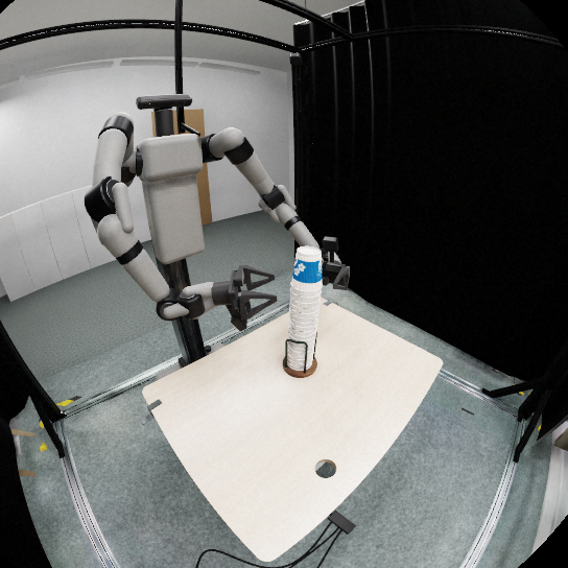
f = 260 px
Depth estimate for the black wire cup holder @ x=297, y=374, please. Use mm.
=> Approximately 735 mm.
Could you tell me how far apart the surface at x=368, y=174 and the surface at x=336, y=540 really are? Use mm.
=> Approximately 2221 mm.
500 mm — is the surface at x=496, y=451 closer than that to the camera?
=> No.
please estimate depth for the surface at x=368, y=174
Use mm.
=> Approximately 1816 mm.
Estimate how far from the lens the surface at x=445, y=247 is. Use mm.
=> Approximately 1492 mm.
